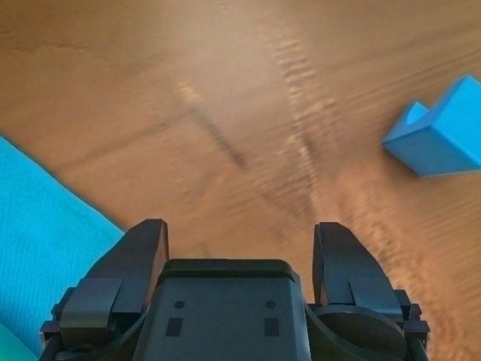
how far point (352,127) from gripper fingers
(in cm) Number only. 11.7
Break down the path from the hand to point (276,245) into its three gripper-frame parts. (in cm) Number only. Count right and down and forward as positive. (1.6, 4.6, 6.7)
